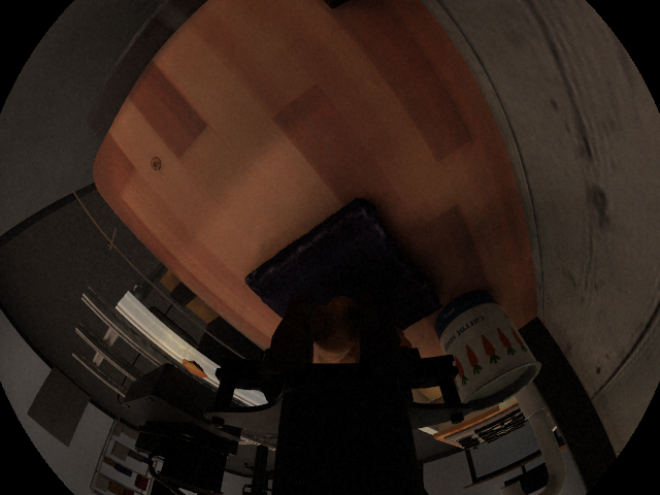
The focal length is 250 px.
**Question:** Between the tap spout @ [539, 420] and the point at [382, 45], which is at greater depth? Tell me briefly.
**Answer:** the tap spout @ [539, 420]

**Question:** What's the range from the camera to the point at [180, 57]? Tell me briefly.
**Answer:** 9.1 cm or so.

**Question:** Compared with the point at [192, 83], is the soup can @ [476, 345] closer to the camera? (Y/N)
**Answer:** N

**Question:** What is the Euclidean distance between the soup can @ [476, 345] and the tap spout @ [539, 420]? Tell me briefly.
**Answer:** The distance is about 27.7 cm.

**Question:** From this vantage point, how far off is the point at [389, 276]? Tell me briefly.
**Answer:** 14.5 cm or so.

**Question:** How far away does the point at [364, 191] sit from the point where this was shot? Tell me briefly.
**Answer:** Approximately 13.5 cm.

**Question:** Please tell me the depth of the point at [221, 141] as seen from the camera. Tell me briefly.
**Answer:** About 11.9 cm from the camera.

